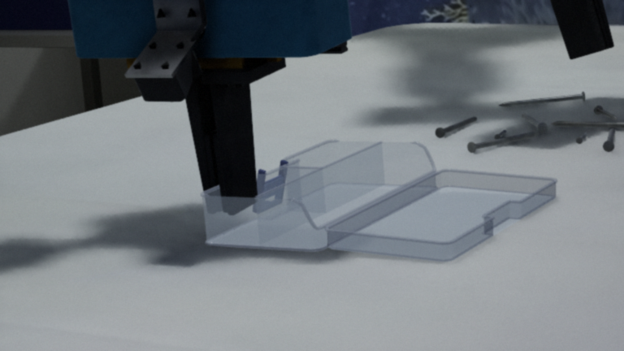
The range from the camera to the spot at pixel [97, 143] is 118cm.
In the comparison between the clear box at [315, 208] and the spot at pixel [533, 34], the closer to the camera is the clear box at [315, 208].
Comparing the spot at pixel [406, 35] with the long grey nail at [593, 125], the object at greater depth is the spot at pixel [406, 35].
